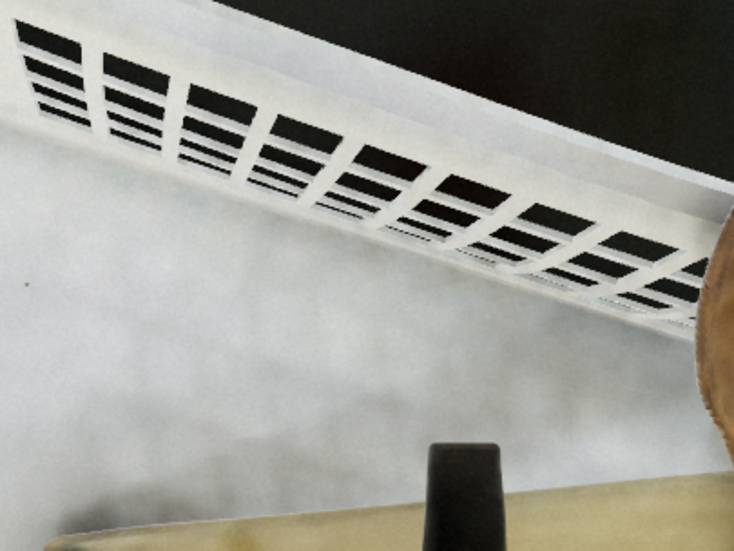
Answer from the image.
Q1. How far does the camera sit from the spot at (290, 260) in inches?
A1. about 13 inches

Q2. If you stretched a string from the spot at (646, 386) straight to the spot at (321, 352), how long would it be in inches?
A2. about 3 inches

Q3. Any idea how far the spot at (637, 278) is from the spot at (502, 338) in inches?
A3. about 3 inches

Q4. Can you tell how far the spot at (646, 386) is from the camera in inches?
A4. about 14 inches

